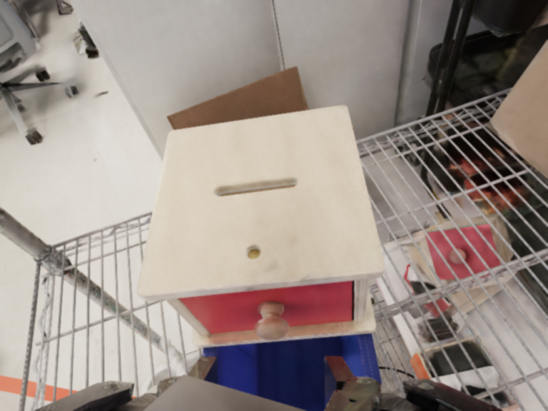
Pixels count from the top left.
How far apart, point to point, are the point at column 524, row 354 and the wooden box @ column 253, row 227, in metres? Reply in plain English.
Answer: Going straight from the point at column 524, row 354 to the wooden box @ column 253, row 227 covers 0.792m.
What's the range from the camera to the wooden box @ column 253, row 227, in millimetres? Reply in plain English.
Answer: Relative to the camera, the wooden box @ column 253, row 227 sits at a depth of 243mm.
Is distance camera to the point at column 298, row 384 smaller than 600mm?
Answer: yes
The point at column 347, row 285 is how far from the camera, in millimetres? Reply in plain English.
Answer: Looking through the camera, the point at column 347, row 285 is about 243mm away.
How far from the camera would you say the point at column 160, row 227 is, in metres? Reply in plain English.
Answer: Along the camera's viewing axis, the point at column 160, row 227 is 0.255m out.
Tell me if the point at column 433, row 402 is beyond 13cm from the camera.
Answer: no
